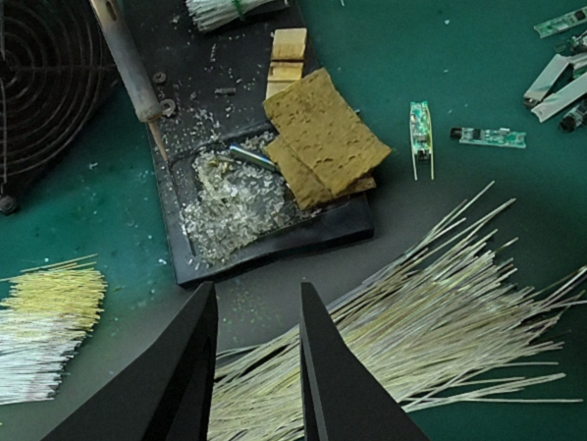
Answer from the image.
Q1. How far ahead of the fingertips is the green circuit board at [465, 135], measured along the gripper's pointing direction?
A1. Roughly 5.0 inches

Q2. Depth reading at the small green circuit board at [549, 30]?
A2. Roughly 9.6 inches

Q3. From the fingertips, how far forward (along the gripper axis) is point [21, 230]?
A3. Roughly 4.4 inches

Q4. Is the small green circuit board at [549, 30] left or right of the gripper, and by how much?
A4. Right 5.9 inches

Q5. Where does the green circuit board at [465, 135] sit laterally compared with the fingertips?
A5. Right 3.9 inches

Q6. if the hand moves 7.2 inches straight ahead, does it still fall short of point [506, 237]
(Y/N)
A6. N

